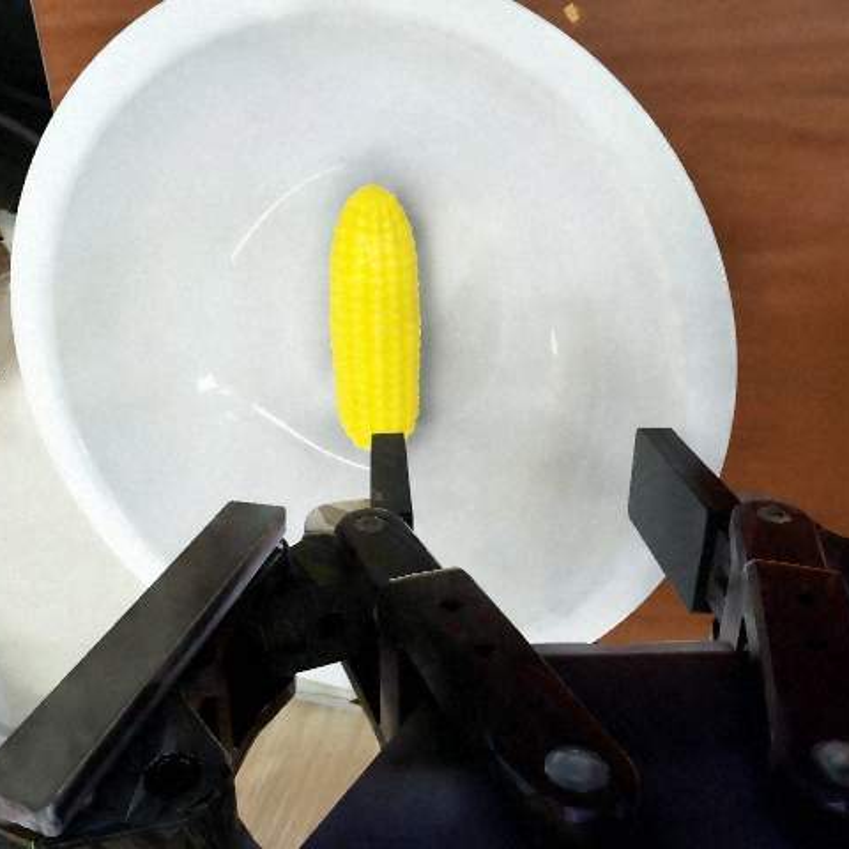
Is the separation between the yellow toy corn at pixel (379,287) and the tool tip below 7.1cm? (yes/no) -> No.
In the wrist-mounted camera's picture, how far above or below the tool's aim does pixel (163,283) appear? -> Up by 1.5cm.
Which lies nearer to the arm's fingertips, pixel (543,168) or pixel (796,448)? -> Pixel (543,168).
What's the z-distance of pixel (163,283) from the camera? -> 27.3cm.
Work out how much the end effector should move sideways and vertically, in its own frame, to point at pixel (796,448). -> Right by 10.6cm; down by 3.0cm.
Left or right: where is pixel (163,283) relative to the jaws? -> Left.
